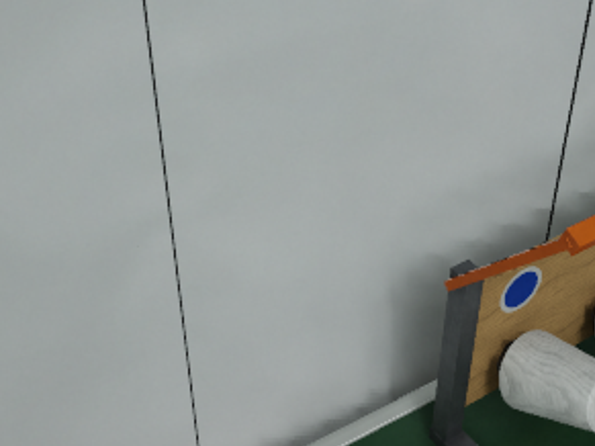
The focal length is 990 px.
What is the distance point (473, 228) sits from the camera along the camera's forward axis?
3.271 ft

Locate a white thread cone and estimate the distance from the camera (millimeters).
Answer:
[585,391], 808 millimeters

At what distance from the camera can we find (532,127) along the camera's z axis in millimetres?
951

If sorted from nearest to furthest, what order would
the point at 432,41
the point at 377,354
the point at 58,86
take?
the point at 58,86, the point at 432,41, the point at 377,354

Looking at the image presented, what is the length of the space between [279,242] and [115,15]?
0.873ft

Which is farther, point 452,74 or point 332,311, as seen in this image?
point 332,311

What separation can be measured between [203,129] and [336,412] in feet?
1.329

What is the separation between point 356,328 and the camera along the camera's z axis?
3.298 ft

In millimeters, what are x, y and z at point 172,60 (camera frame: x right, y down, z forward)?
(-90, -119, 749)

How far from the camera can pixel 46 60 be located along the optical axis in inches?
27.79

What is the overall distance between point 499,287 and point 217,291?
25.0cm

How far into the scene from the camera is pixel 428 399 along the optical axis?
3.301ft

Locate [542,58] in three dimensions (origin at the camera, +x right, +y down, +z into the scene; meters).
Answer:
(0.227, -0.153, 0.904)

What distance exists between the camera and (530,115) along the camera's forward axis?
940 mm

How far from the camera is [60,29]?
0.698 meters

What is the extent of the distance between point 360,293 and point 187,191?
238 mm

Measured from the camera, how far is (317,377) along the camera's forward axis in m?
1.021
